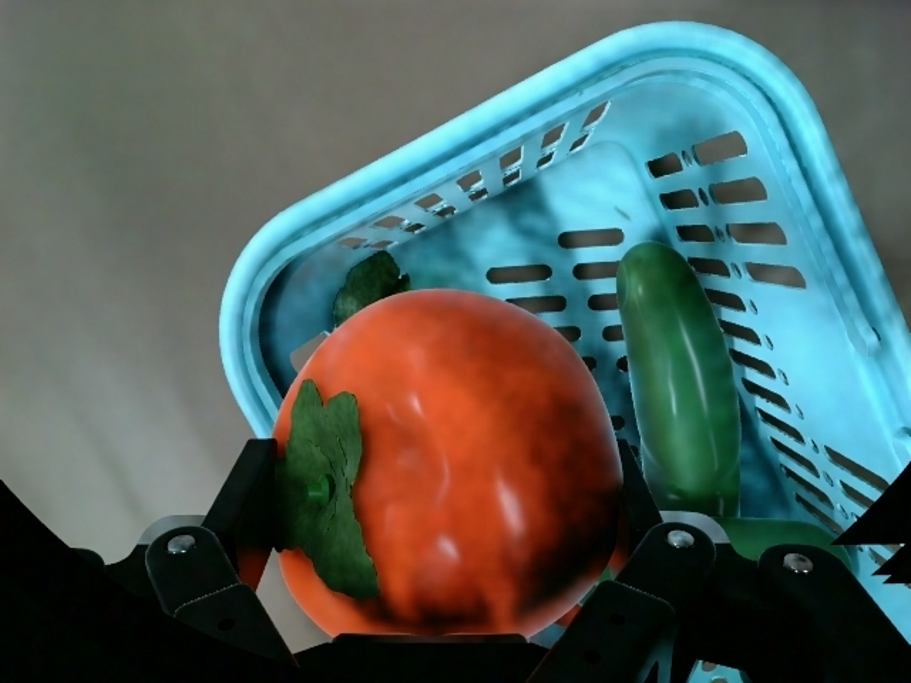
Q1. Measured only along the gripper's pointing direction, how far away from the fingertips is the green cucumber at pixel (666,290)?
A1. 15.1 centimetres ahead.

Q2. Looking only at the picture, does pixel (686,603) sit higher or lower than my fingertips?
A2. Pixel (686,603) is lower in the picture.

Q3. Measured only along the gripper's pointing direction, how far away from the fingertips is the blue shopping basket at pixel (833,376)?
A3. 6.8 centimetres ahead.

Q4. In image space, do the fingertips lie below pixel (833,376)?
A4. Yes.

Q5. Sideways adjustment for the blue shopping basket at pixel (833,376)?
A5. About 13.7 centimetres right.

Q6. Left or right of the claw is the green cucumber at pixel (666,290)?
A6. I'd say right.

